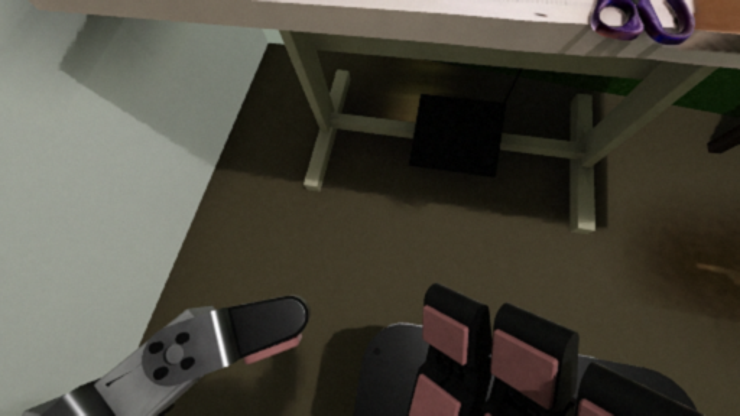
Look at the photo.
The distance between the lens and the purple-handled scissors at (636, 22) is 30.7 centimetres.
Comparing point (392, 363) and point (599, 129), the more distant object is point (599, 129).
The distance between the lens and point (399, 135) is 110.2 centimetres.
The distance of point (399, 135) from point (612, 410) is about 105.9 centimetres.
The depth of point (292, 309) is 11.8 centimetres.
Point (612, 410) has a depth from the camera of 9.3 centimetres.
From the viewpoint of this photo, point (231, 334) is 11.3 centimetres away.
